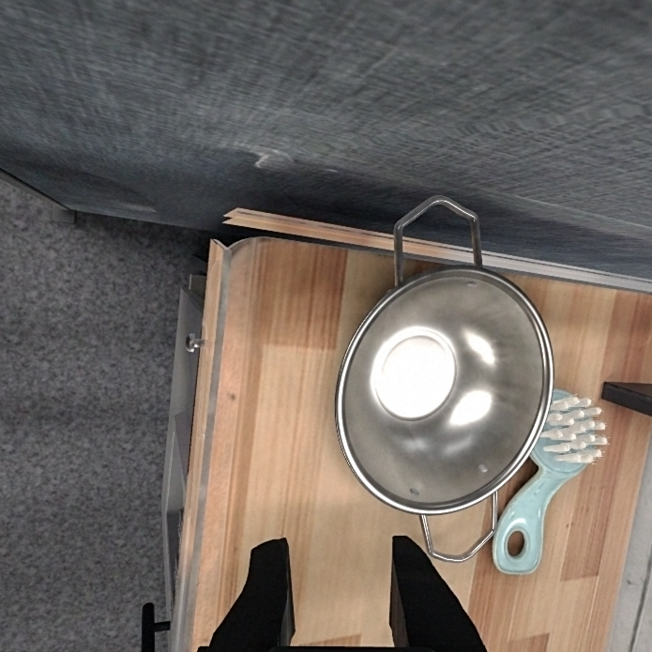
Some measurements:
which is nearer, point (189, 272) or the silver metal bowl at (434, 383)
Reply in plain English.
The silver metal bowl at (434, 383) is the nearer one.
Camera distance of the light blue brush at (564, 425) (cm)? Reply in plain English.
It's about 22 cm away.
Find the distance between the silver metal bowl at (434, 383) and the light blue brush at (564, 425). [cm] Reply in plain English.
~7 cm
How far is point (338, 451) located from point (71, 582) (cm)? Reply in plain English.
Close to 76 cm.
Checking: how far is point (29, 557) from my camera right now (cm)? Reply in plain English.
73 cm from the camera.
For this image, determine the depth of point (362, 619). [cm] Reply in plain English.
Close to 22 cm.
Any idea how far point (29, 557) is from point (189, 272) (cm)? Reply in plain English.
Approximately 49 cm.
